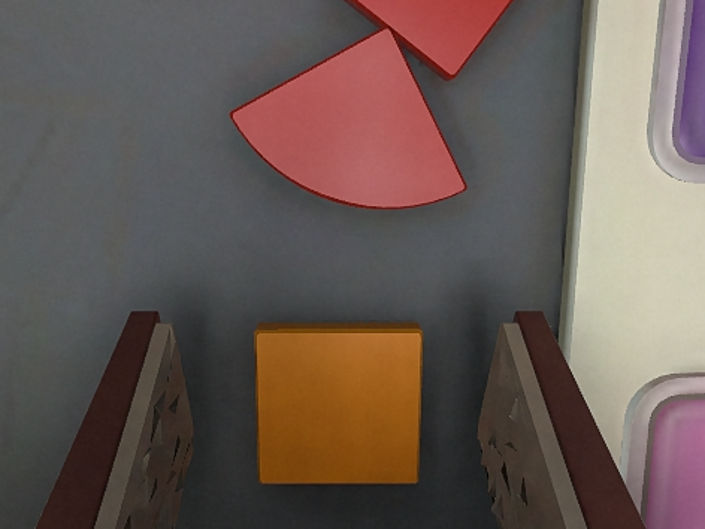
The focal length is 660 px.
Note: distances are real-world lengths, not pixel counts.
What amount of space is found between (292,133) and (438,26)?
0.083 ft

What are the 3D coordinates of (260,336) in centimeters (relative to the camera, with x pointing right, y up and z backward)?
(-1.4, -1.1, -10.1)

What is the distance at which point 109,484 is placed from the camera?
0.064 metres

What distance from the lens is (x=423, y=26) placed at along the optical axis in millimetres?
93

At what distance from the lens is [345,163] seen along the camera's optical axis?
96 mm

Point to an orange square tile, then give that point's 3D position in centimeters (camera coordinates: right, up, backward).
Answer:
(369, 377), at (0.3, -1.8, -10.3)

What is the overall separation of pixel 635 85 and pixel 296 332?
60 millimetres

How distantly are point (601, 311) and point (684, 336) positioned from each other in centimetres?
1.4

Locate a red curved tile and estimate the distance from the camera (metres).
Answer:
(384, 120), 0.095 metres

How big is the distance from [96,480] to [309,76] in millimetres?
60

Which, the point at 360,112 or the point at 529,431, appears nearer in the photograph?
the point at 529,431

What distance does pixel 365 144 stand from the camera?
0.315 feet

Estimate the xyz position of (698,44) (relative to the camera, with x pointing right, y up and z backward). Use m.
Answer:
(0.048, 0.030, -0.094)

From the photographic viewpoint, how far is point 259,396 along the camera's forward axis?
0.103m

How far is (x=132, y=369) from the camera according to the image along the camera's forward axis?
76mm

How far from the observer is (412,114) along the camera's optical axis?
95 mm

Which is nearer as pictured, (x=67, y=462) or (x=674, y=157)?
(x=67, y=462)

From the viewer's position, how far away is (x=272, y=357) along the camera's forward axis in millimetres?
102
